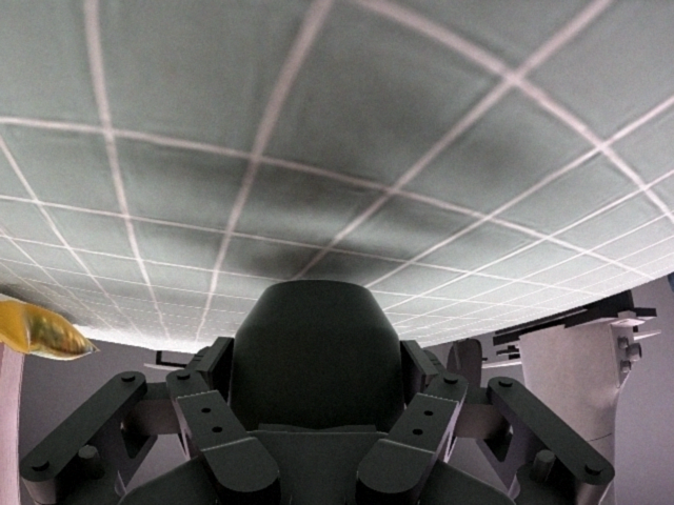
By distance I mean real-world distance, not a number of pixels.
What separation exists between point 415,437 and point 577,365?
1.173ft

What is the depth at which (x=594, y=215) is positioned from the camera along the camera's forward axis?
106 mm

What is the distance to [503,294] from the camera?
0.683 ft

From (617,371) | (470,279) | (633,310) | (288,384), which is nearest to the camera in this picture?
(288,384)

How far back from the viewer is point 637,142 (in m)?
0.066

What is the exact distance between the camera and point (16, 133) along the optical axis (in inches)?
2.37

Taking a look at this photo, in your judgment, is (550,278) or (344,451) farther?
(550,278)

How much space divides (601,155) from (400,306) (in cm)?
17.2

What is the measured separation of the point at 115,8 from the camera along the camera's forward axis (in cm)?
3.9

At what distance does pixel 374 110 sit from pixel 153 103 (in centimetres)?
4.7

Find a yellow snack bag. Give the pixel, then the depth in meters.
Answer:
[48,335], 0.275 meters

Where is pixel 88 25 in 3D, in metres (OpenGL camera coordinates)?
(-0.043, 0.040, -0.041)

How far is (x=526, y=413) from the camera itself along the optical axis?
8.2 centimetres

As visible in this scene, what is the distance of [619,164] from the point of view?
76mm

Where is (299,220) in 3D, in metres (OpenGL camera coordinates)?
(-0.012, 0.011, -0.113)

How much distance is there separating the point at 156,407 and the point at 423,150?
0.108 meters

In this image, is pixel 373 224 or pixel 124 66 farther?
pixel 373 224

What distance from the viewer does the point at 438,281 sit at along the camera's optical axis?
0.178 m
